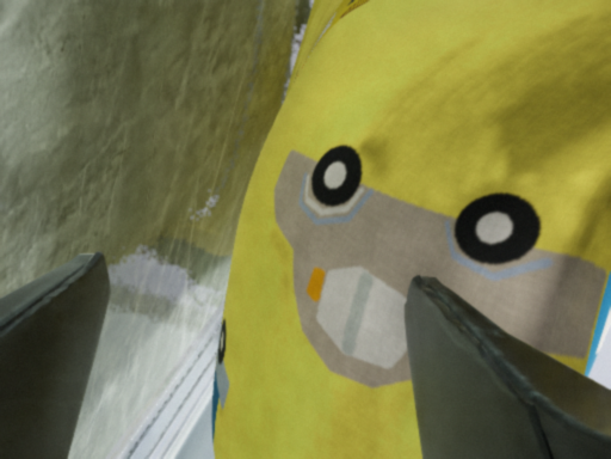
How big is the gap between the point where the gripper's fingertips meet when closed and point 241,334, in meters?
0.07

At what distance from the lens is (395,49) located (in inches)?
7.37

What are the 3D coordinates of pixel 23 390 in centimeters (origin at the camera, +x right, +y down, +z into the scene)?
(-4.5, 2.6, 10.9)

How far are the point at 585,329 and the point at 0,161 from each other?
173mm

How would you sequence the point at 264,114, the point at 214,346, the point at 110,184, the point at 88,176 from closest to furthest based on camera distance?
the point at 88,176
the point at 110,184
the point at 264,114
the point at 214,346

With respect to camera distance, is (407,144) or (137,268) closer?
(407,144)

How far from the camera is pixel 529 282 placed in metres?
0.16

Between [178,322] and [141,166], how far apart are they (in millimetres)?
165

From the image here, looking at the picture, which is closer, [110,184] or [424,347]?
[424,347]

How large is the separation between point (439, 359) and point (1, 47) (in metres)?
0.15

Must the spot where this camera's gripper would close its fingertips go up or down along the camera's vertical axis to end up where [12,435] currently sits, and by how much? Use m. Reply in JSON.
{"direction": "down", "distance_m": 0.025}

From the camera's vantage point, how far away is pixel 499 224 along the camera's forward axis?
159 millimetres

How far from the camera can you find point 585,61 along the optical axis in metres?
0.15

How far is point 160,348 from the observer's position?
0.43 meters

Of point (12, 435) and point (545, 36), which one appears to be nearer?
point (12, 435)

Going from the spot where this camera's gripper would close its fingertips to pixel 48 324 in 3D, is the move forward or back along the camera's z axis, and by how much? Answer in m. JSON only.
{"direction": "back", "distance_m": 0.028}

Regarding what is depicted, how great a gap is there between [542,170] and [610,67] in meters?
0.03

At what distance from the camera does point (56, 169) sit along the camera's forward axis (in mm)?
244

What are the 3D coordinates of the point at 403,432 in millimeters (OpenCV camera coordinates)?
(26, 53, 179)

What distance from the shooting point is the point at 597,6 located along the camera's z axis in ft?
0.51

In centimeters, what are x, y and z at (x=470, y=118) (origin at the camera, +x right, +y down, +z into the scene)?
(3.9, -2.6, 15.9)

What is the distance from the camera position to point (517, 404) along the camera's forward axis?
0.09 m

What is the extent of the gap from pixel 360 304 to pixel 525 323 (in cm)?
4.1

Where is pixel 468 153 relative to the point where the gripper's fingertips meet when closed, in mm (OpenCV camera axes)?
(48, -24, 14)

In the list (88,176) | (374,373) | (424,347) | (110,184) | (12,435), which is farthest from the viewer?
(110,184)

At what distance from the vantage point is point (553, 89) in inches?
5.89

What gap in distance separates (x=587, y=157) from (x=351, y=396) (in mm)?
86
